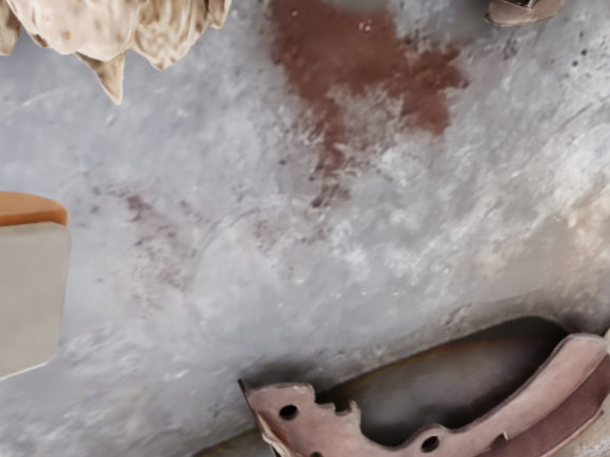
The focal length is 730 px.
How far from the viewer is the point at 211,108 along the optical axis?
273mm

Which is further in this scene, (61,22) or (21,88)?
(21,88)

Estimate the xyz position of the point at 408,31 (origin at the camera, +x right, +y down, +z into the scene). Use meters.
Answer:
(0.040, -0.076, 0.288)

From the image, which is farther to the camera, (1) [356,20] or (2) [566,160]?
(2) [566,160]

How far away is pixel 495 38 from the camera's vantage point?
11.94 inches

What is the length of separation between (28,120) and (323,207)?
12.3 cm

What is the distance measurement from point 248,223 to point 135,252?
47 mm

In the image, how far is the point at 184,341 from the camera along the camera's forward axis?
12.53 inches

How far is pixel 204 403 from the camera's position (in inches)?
13.32

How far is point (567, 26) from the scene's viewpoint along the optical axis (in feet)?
1.028

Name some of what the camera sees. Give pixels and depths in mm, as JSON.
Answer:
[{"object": "rusty brown brake shoe", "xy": [330, 447], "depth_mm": 350}]

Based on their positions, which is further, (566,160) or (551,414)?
(551,414)

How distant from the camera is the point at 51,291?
0.357 feet

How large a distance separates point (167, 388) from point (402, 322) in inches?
4.61

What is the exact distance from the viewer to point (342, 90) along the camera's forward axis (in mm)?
289

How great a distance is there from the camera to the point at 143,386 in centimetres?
32.2

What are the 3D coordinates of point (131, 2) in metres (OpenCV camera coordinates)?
(-0.042, -0.055, 0.176)

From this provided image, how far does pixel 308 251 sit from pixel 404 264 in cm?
5.0
